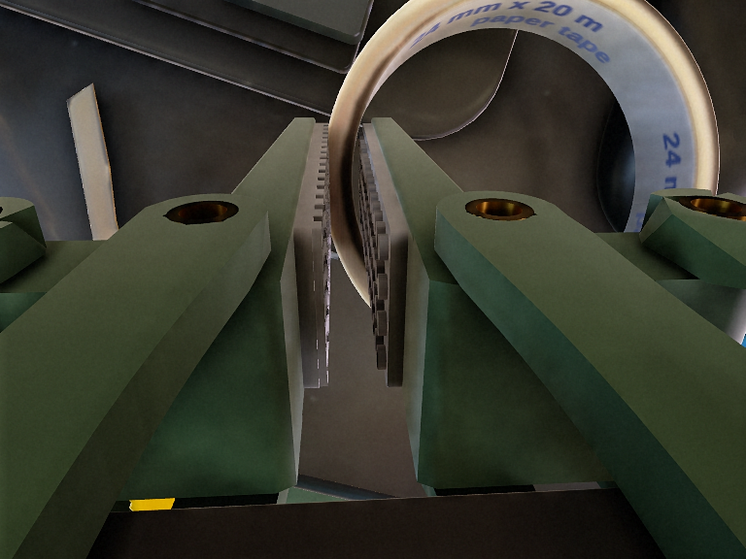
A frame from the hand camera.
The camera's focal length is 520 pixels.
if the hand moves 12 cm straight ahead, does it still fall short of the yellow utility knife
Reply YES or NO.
NO.

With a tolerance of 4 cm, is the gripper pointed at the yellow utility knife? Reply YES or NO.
NO.

